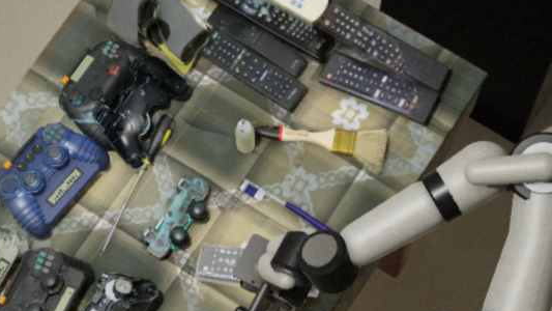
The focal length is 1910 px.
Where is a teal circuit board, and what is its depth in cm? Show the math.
Position in the image: (178, 235)
Edge pixels: (154, 255), (204, 181)
Apparent size = √((204 - 154)² + (255 - 181)²) = 89 px
Physical size ≈ 13.0 cm
Distance from the camera = focal length × physical size / apparent size = 1910 × 13.0 / 89 = 279.0 cm
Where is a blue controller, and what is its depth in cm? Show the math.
Position in the image: (30, 176)
Edge pixels: (12, 215), (83, 135)
Apparent size = √((83 - 12)² + (215 - 135)²) = 107 px
Physical size ≈ 15.4 cm
Distance from the camera = focal length × physical size / apparent size = 1910 × 15.4 / 107 = 274.9 cm
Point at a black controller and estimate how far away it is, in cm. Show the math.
Position in the image: (94, 74)
Edge pixels: (81, 131), (115, 40)
Apparent size = √((115 - 81)² + (131 - 40)²) = 97 px
Physical size ≈ 14.4 cm
Distance from the camera = focal length × physical size / apparent size = 1910 × 14.4 / 97 = 283.5 cm
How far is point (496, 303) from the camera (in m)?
2.278
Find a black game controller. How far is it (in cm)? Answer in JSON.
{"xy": [38, 272], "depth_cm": 265.4}
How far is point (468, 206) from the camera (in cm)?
231.3
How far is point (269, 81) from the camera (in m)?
2.759
